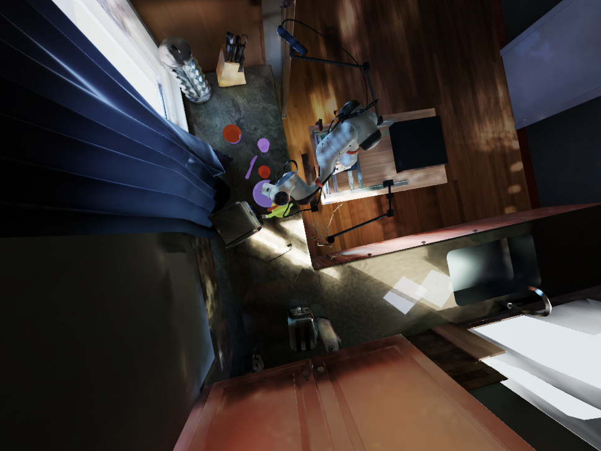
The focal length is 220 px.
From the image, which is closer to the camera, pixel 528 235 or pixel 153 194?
pixel 153 194

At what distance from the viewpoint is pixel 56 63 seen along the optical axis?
0.479 metres

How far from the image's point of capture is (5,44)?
367mm

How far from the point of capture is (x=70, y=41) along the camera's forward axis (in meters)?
0.505

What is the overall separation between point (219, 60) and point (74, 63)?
1.031m

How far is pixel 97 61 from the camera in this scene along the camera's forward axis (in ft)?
1.983

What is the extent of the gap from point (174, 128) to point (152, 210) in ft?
1.457

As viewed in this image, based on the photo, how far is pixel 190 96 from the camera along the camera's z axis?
4.587ft

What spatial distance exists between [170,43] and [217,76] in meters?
0.351

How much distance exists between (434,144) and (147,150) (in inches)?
70.72

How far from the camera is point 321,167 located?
986mm

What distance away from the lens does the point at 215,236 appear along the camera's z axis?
55.82 inches

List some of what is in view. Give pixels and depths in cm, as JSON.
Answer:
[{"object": "countertop appliance", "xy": [237, 220], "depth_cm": 115.2}, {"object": "wooden knife block", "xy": [227, 63], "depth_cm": 130.3}, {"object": "toaster", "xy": [302, 323], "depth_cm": 135.6}, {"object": "tall silver cylinder", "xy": [176, 58], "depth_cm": 114.9}]

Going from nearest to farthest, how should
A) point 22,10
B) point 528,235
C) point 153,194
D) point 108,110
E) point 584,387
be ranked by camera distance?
point 22,10 → point 108,110 → point 153,194 → point 584,387 → point 528,235

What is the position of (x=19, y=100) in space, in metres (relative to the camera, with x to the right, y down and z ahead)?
(-0.492, -0.219, 0.384)

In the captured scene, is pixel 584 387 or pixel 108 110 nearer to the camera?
pixel 108 110

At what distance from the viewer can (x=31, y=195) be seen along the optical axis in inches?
15.59

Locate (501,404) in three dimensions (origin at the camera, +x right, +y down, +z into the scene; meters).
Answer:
(0.885, 0.789, 0.987)
